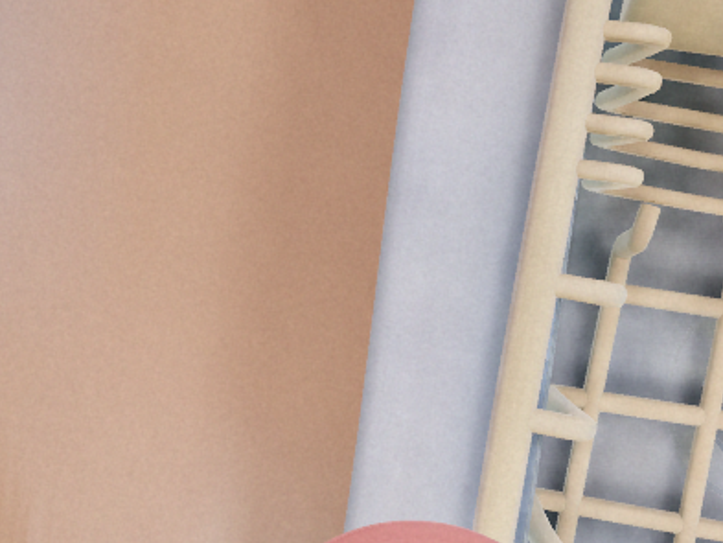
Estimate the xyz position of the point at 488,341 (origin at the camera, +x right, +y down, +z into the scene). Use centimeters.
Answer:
(2.4, 1.3, 22.1)

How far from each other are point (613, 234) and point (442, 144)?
0.228 ft

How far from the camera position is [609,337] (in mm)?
266

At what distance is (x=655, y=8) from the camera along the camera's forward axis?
23.2 cm

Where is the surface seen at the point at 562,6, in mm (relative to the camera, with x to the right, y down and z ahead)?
(37, -48, 221)

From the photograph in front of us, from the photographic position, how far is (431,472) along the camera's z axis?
0.221 metres

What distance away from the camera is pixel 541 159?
0.214 meters

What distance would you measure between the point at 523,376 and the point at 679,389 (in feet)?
0.255

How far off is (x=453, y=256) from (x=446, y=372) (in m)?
0.022

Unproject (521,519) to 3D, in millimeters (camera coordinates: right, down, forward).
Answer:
(30, 47, 222)

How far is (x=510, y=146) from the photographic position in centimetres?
22.2

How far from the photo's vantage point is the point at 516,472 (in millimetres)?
212

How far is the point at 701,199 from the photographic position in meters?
0.252

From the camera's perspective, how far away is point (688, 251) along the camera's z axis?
27.4 cm

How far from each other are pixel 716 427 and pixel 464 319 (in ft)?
0.260

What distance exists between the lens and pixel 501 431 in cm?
21.2
